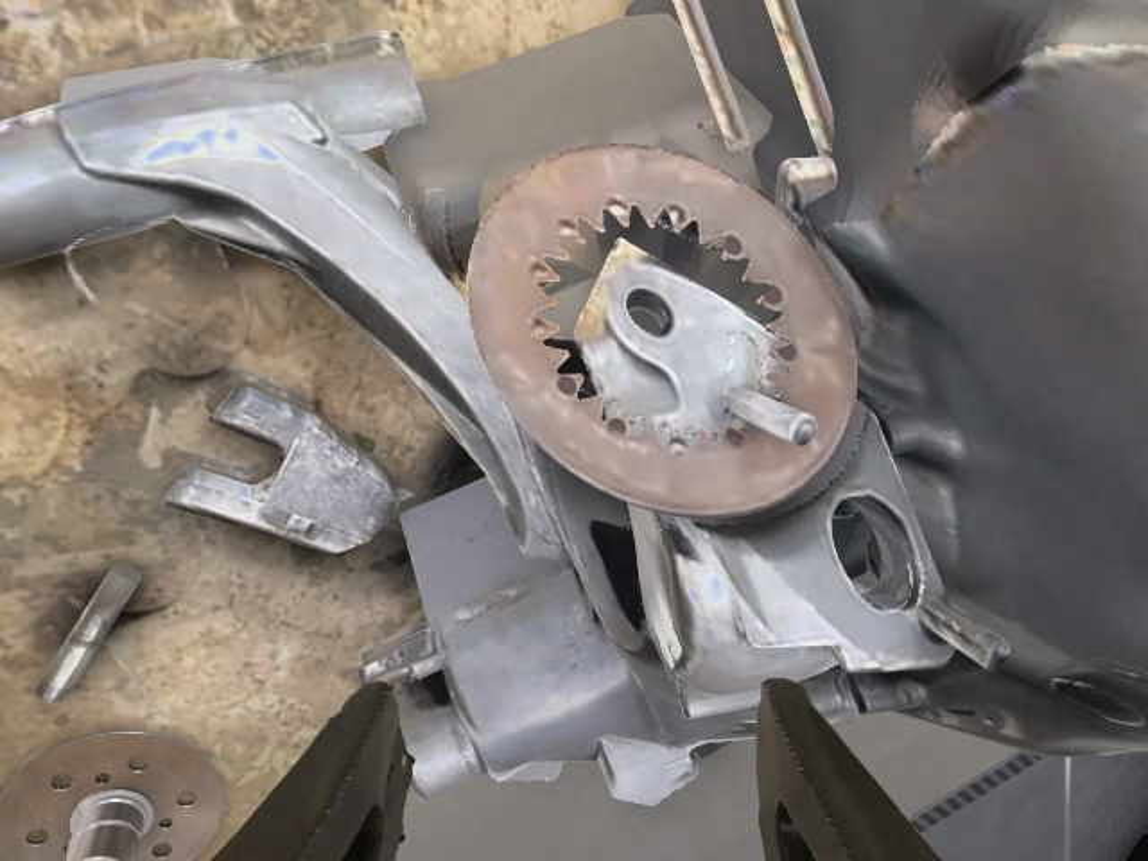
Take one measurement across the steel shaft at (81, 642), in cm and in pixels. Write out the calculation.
Real size ≈ 7.6 cm
Endpoints: (45, 700), (131, 565)
Size in the image = √((131 - 45)² + (700 - 565)²) = 160 px
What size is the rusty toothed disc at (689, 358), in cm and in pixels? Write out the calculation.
Real size ≈ 11.5 cm
Endpoints: (512, 181), (812, 481)
Size in the image = √((812 - 512)² + (481 - 181)²) = 424 px
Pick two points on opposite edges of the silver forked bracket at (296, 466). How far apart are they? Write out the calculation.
Real size ≈ 6.4 cm
Endpoints: (267, 534), (318, 418)
Size in the image = √((318 - 267)² + (534 - 418)²) = 127 px
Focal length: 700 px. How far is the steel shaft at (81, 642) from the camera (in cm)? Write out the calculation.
Depth = focal length · real size / size in the image = 700 · 7.6 / 160 = 33.2 cm
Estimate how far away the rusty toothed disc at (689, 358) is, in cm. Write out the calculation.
Depth = focal length · real size / size in the image = 700 · 11.5 / 424 = 19.0 cm
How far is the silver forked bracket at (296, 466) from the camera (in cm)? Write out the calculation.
Depth = focal length · real size / size in the image = 700 · 6.4 / 127 = 35.3 cm
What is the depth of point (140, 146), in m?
0.251
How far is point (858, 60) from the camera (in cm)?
18.6
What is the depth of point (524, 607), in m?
0.304
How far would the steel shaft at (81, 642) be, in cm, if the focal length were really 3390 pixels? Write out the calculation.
Depth = focal length · real size / size in the image = 3390 · 7.6 / 160 = 161.0 cm
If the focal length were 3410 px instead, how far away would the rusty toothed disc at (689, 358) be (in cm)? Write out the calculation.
Depth = focal length · real size / size in the image = 3410 · 11.5 / 424 = 92.5 cm
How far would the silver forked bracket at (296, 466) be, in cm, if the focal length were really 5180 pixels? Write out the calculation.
Depth = focal length · real size / size in the image = 5180 · 6.4 / 127 = 261.0 cm
